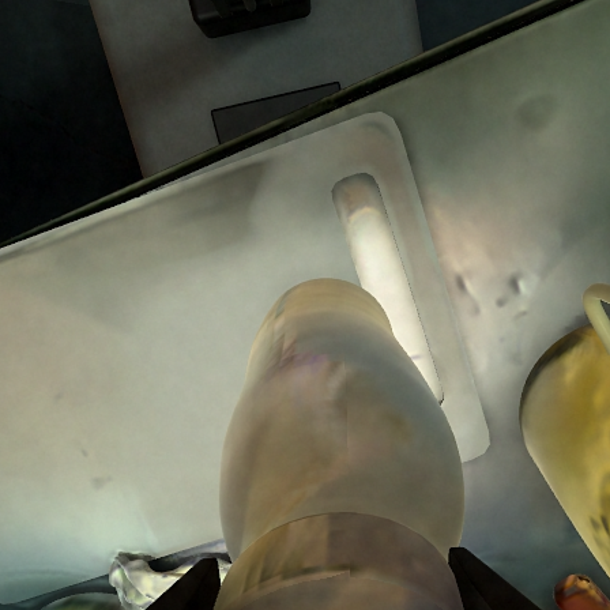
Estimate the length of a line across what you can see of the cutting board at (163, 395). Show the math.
Actual size ~ 19.9 cm
Edges: (102, 211), (212, 540)
Size in pixels = sqrt((212 - 102)**2 + (540 - 211)**2) = 347 px
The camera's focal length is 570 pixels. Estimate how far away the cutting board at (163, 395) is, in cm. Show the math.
Distance from the camera = focal length * actual size / size in pixels = 570 * 19.9 / 347 = 32.7 cm
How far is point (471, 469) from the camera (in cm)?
35.0
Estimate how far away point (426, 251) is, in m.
0.301
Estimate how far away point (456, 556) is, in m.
0.102
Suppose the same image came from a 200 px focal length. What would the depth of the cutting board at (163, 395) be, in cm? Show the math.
Distance from the camera = focal length * actual size / size in pixels = 200 * 19.9 / 347 = 11.5 cm
